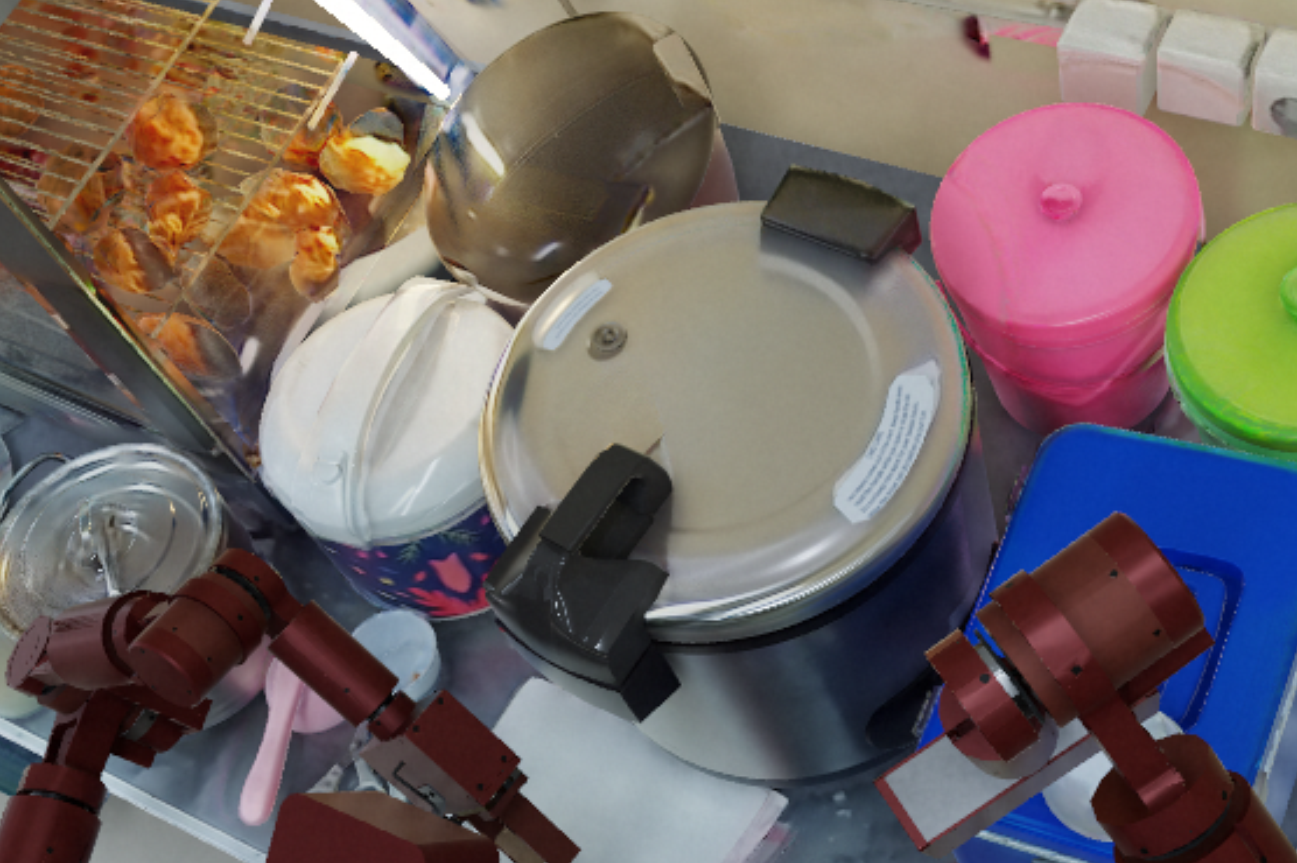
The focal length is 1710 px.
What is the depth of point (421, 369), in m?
1.537
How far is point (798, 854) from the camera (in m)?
1.465
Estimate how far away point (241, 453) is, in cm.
160.7
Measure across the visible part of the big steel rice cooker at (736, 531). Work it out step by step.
True span ≈ 48.3 cm
Edges: (685, 210), (777, 788)
Apparent span = √((777 - 685)² + (788 - 210)²) = 585 px
